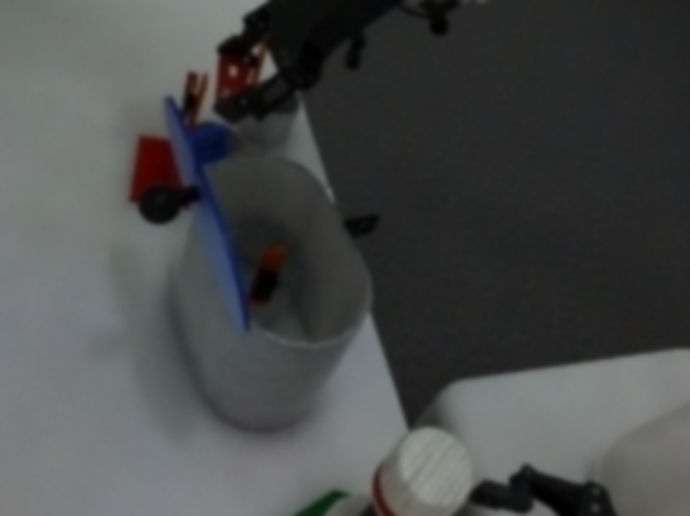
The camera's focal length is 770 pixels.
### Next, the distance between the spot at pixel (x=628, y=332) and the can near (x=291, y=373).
141.3 cm.

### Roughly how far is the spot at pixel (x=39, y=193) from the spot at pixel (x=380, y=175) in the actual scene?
122.8 cm.

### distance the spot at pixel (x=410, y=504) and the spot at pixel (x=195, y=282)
21.7 cm.

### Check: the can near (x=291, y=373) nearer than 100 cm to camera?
Yes.

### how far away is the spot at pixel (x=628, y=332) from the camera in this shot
172.1 cm.

